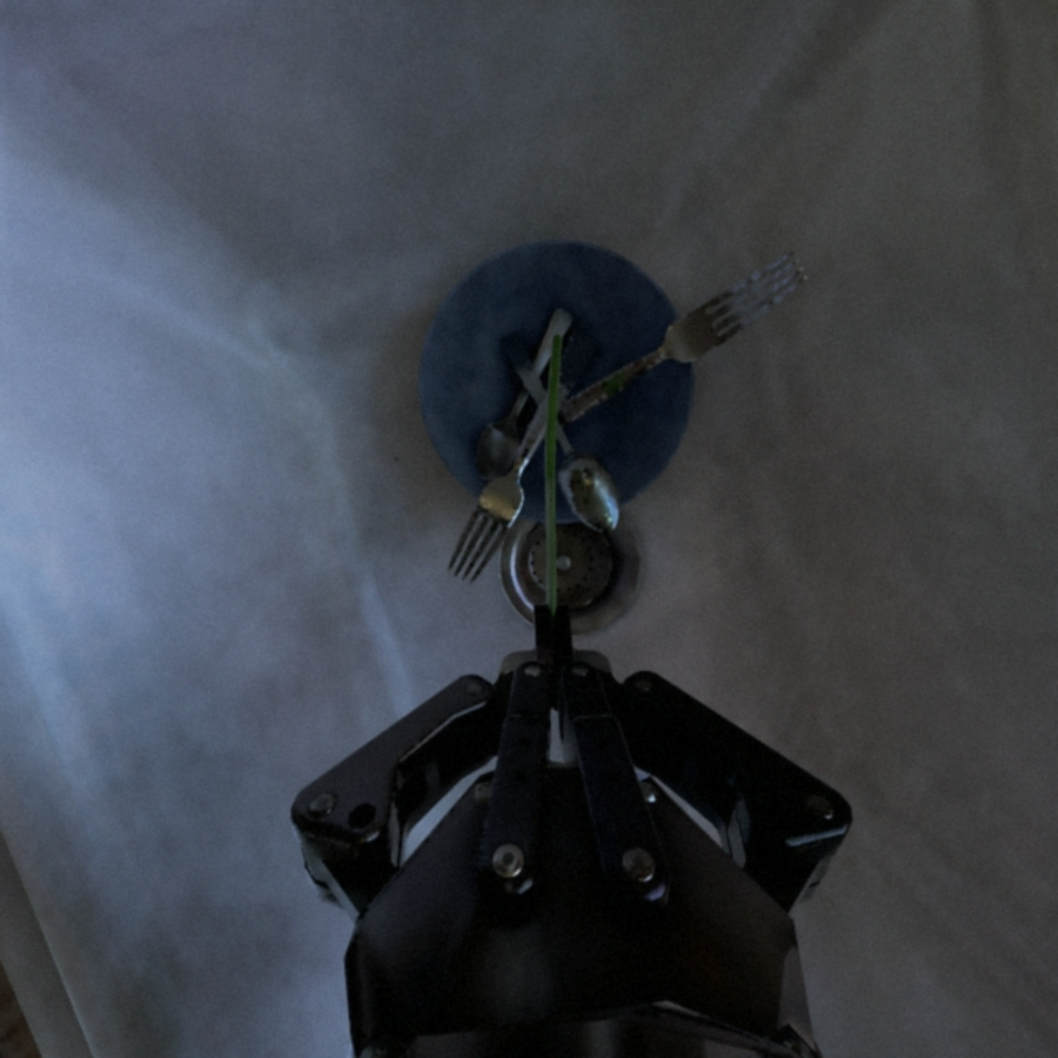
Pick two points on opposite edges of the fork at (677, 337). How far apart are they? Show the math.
Physical size ≈ 2.4 cm
Edge pixels: (670, 326), (690, 360)
Apparent size = √((690 - 670)² + (360 - 326)²) = 39 px
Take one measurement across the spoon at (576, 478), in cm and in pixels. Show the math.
Physical size ≈ 3.3 cm
Edge pixels: (559, 487), (606, 464)
Apparent size = √((606 - 559)² + (487 - 464)²) = 52 px
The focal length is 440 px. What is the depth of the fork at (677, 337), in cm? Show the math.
Distance from the camera = focal length · physical size / apparent size = 440 · 2.4 / 39 = 27.1 cm
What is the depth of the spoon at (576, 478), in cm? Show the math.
Distance from the camera = focal length · physical size / apparent size = 440 · 3.3 / 52 = 27.9 cm
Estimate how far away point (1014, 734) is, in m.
0.211
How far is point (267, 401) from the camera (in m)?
0.309
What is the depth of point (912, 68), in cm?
17.2
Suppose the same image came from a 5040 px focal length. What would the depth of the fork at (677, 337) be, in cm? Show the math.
Distance from the camera = focal length · physical size / apparent size = 5040 · 2.4 / 39 = 310.2 cm
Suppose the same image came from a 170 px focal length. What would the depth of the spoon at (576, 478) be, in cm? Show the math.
Distance from the camera = focal length · physical size / apparent size = 170 · 3.3 / 52 = 10.8 cm
